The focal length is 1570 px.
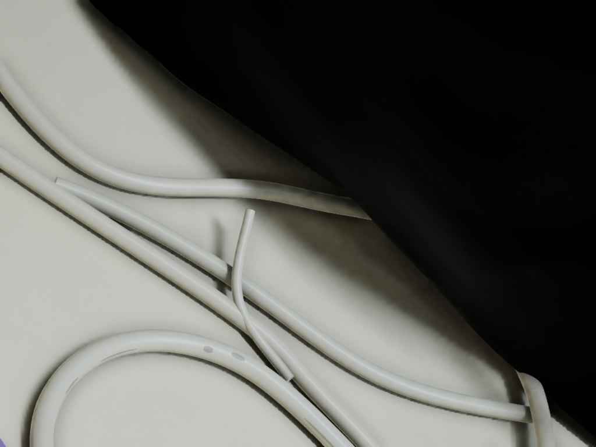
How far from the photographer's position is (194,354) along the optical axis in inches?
22.87

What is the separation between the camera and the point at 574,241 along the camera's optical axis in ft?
1.820

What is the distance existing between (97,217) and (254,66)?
0.085 metres

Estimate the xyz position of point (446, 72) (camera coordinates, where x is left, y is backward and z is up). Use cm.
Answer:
(-5.1, -54.2, 5.2)

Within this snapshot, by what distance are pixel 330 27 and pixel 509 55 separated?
68 millimetres

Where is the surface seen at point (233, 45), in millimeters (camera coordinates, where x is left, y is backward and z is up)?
(25, -609, 69)

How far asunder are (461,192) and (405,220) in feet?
0.182

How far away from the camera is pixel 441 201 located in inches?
22.69

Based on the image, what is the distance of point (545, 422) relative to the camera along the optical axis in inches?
24.53

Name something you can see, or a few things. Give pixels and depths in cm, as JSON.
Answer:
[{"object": "light grey cable", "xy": [188, 281], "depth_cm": 59.5}]

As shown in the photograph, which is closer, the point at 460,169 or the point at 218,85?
the point at 460,169

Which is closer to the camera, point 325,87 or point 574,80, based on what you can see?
point 574,80

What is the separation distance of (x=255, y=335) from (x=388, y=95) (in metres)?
0.106

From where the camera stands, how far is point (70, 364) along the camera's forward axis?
552 mm

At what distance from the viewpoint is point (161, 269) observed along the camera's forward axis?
59.5 cm

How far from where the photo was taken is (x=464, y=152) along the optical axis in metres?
0.551

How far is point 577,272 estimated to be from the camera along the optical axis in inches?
22.25

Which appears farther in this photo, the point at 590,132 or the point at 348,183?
the point at 348,183
